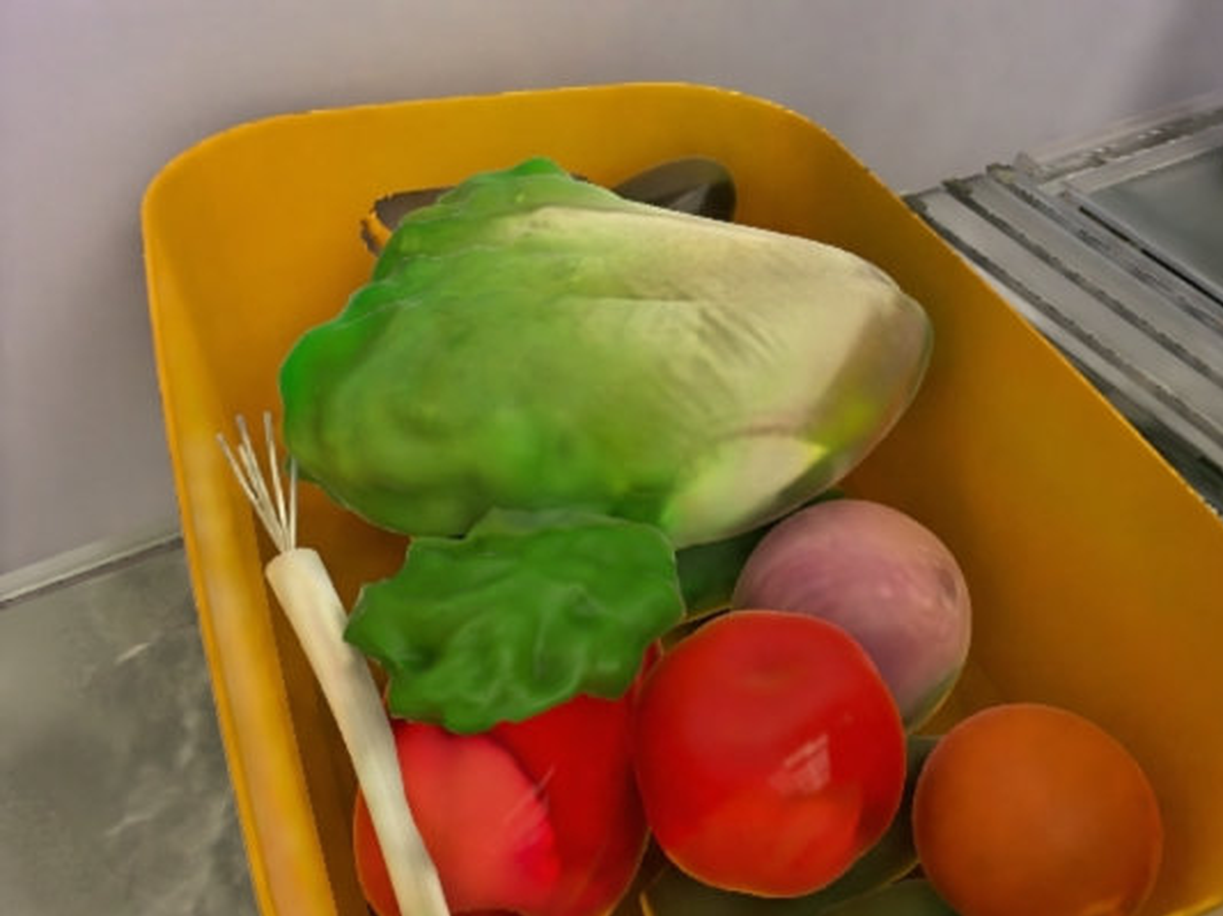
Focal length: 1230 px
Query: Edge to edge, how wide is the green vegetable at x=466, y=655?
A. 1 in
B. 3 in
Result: B
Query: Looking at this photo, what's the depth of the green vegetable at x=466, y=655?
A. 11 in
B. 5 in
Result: A
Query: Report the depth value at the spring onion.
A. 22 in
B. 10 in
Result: B
